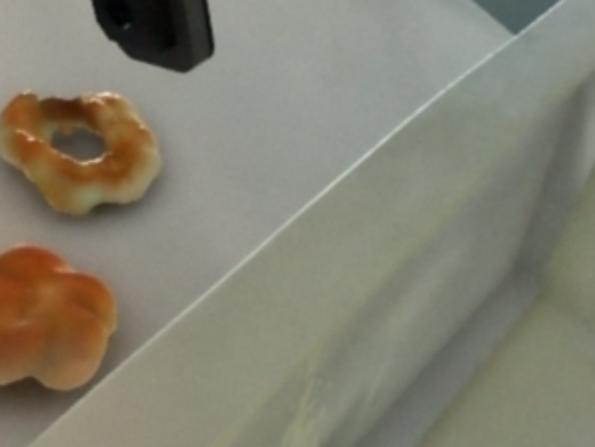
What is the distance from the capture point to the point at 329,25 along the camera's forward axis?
0.826 meters

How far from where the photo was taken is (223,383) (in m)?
0.181

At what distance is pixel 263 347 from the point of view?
0.188m

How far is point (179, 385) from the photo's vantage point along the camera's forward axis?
0.589 feet

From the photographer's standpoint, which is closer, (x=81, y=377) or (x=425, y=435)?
(x=425, y=435)

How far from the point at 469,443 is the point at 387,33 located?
1.777 ft

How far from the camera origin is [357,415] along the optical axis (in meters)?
0.311

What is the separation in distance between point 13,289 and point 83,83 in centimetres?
23.7

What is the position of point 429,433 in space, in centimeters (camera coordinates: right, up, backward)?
(4.8, -7.6, -34.6)

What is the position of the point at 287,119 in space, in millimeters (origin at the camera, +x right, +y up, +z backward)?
(-6, 77, -727)

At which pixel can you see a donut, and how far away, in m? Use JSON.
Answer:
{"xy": [129, 153], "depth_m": 0.645}

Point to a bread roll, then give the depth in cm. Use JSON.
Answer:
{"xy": [49, 329], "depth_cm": 51.5}

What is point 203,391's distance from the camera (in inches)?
7.05

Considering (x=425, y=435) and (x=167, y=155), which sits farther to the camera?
(x=167, y=155)

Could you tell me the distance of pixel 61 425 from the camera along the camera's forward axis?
17.1cm

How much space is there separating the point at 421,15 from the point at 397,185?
659 mm

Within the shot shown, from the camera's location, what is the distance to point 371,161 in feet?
0.764

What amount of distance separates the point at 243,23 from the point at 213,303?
64.2 cm
